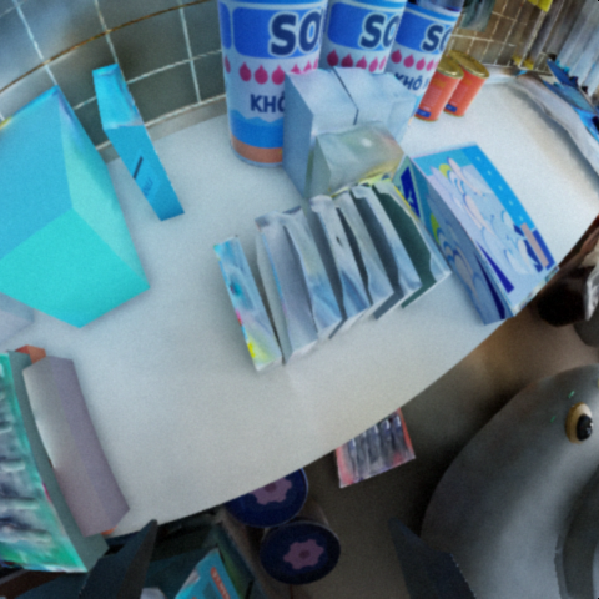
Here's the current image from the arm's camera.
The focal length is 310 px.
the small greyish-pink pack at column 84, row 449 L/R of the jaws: Left
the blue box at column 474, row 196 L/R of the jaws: Right
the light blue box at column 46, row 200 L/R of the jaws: Left
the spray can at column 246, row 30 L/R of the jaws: Left
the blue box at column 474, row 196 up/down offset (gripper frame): Up by 16.9 cm
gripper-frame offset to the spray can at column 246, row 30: Left by 1.4 cm, then up by 24.3 cm, then forward by 3.6 cm
